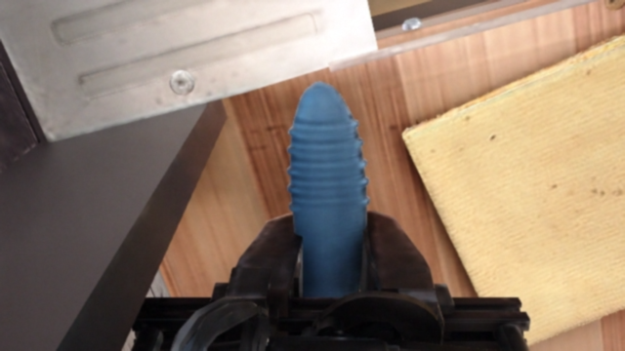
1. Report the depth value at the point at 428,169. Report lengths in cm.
21.1 cm
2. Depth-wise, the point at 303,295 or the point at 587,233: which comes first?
The point at 303,295
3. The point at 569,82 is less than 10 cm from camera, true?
No
